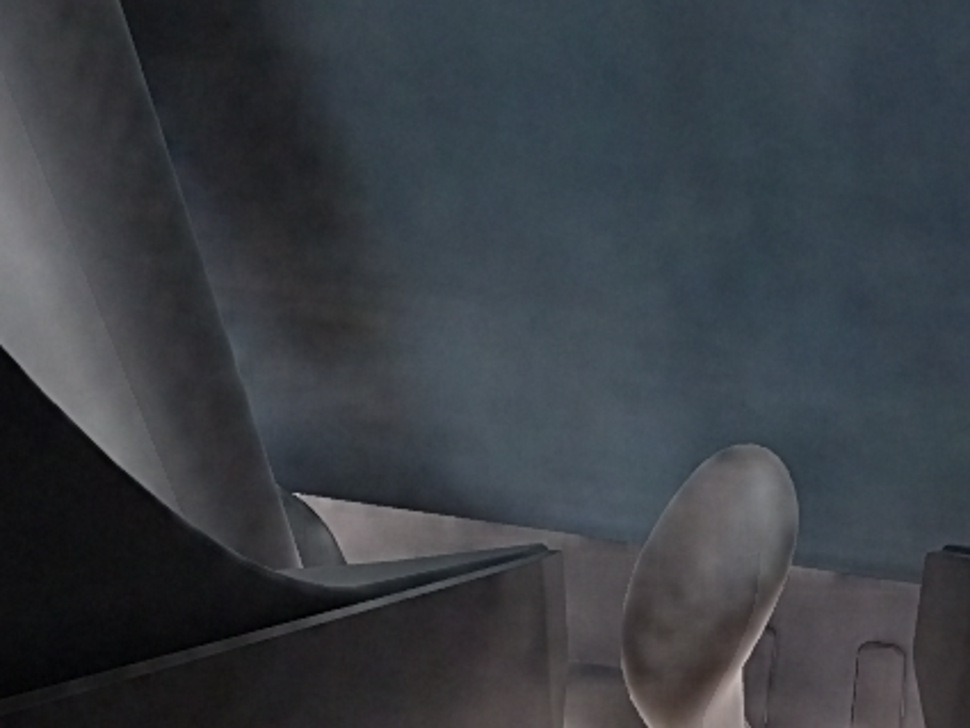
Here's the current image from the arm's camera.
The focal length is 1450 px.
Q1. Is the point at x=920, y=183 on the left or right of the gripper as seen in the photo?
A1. right

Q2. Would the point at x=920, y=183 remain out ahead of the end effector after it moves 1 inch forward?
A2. no

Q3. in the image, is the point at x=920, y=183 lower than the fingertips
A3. no

